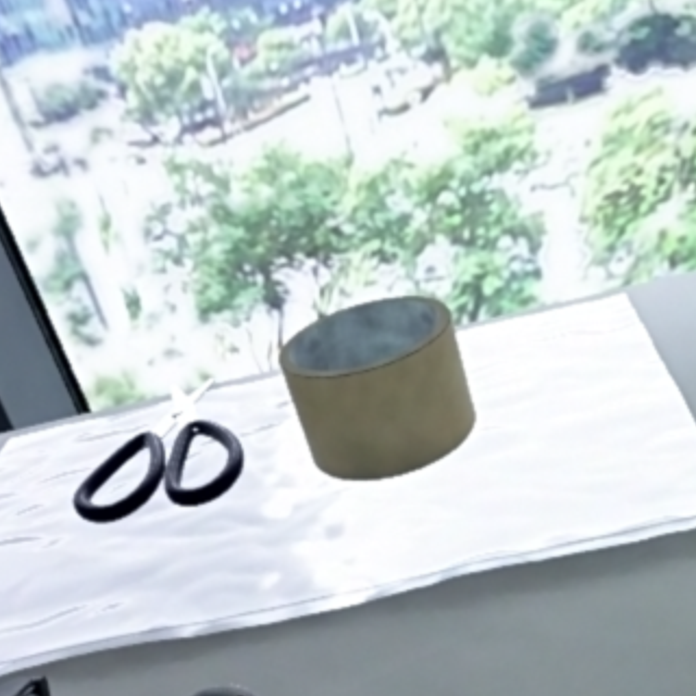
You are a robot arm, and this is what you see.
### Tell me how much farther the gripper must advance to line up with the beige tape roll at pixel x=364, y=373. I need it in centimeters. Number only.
33

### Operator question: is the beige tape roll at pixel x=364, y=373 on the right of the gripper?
no

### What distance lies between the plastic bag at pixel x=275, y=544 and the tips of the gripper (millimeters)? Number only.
357

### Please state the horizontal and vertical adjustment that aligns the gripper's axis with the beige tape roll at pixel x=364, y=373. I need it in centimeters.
left by 2 / down by 12

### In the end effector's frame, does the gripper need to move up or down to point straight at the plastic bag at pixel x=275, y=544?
down

